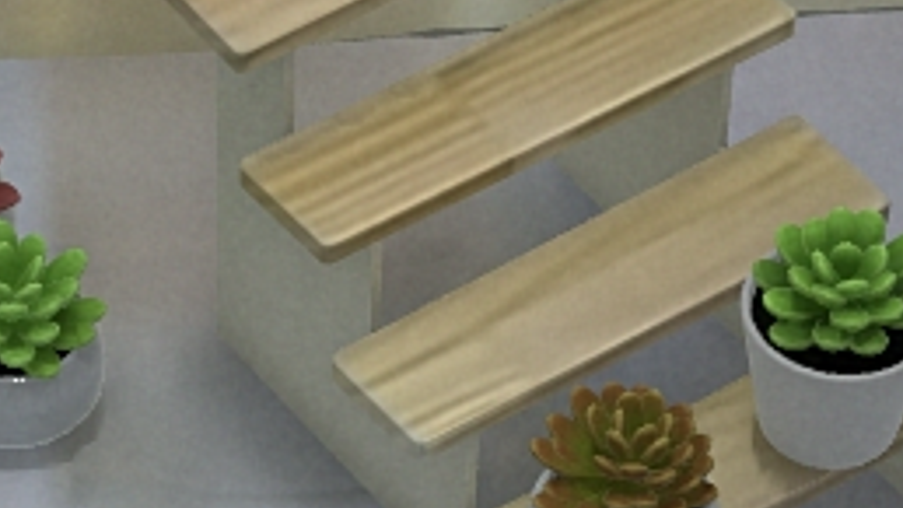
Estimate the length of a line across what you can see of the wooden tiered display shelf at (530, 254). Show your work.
Actual size ≈ 20.9 cm
Edge pixels: (266, 382), (808, 121)
Apparent size = √((808 − 266)² + (382 − 121)²) = 602 px
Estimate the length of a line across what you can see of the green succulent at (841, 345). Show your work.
Actual size ≈ 8.9 cm
Edge pixels: (841, 206), (841, 469)
Apparent size = 469 − 206 = 263 px
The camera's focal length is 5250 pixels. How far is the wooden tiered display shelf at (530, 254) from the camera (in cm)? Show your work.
Distance from the camera = focal length × actual size / apparent size = 5250 × 20.9 / 602 = 182.3 cm
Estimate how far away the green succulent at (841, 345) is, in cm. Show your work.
Distance from the camera = focal length × actual size / apparent size = 5250 × 8.9 / 263 = 177.7 cm
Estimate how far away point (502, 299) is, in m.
1.75
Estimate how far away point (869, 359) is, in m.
1.72
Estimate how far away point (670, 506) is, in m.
1.67
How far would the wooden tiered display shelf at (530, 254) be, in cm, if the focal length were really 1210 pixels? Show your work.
Distance from the camera = focal length × actual size / apparent size = 1210 × 20.9 / 602 = 42.0 cm
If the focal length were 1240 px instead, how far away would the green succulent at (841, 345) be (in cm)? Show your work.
Distance from the camera = focal length × actual size / apparent size = 1240 × 8.9 / 263 = 42.0 cm
